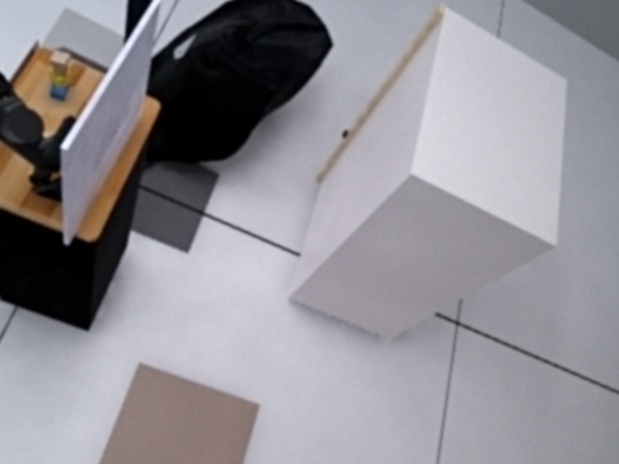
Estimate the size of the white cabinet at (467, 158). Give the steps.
Real span ≈ 103.6 cm
Edges: (363, 328), (530, 58)
Span in pixels = sqrt((530 - 363)^2 + (328 - 58)^2) = 317 px
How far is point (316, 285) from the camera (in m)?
1.952
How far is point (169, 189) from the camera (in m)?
2.099
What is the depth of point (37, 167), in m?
1.046
